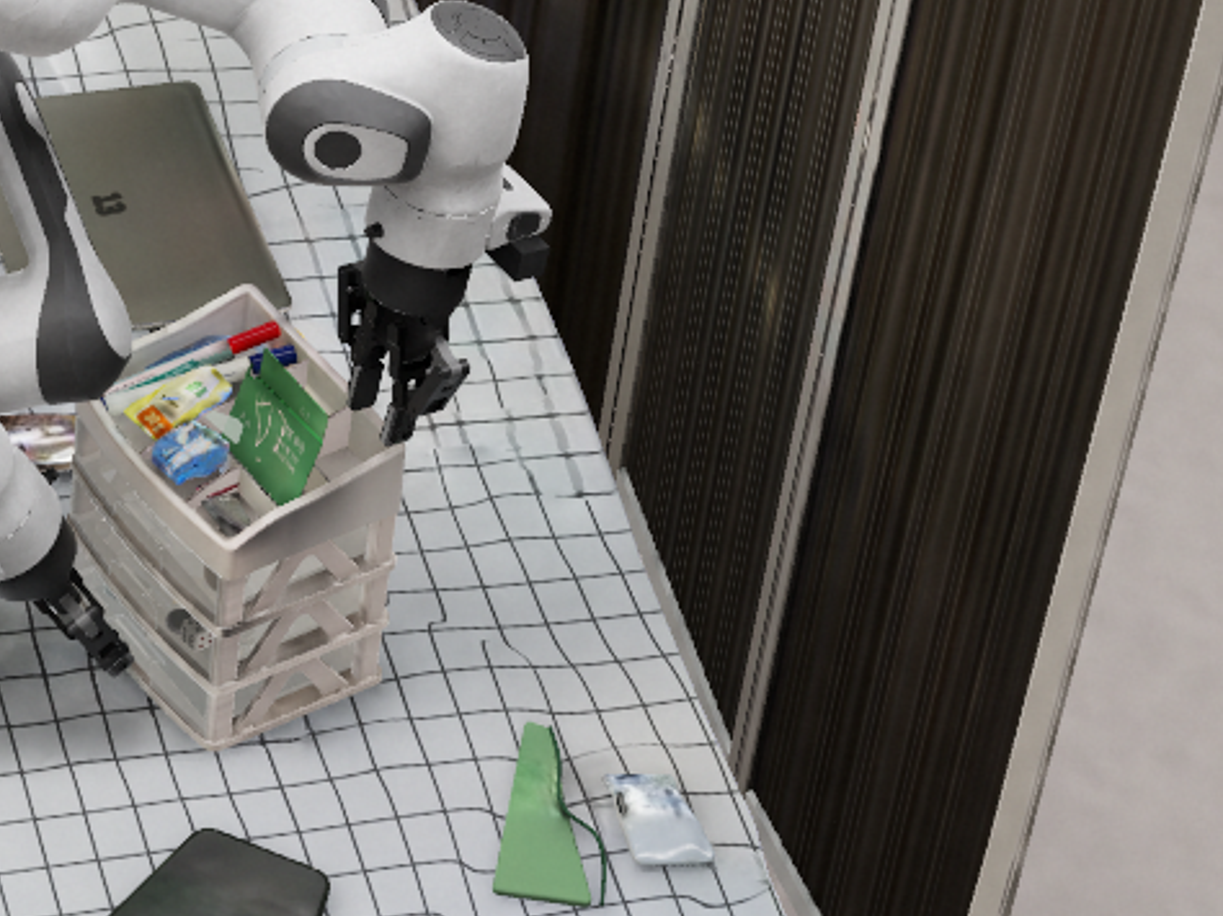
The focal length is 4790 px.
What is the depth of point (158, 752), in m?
3.558
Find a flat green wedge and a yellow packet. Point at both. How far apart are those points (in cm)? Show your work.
Flat green wedge: pixel (548, 826), depth ~ 354.9 cm
Yellow packet: pixel (179, 398), depth ~ 351.9 cm
Offset in the image plane ~ 41.6 cm
Depth offset = 354.9 - 351.9 = 3.0 cm
Straight-line distance = sqrt(offset in the image plane**2 + depth offset**2) = sqrt(41.6**2 + 3.0**2) = 41.7 cm
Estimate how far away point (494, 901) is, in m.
3.497
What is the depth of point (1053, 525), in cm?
382.1
